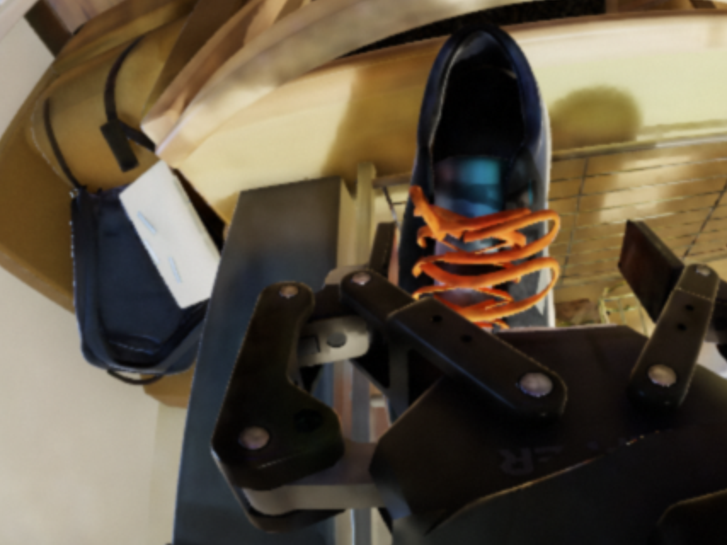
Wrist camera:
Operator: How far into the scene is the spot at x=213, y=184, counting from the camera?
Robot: About 45.9 cm.
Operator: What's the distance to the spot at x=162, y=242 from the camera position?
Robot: About 92.7 cm.
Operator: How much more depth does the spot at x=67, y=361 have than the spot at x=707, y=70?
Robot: About 71.7 cm.
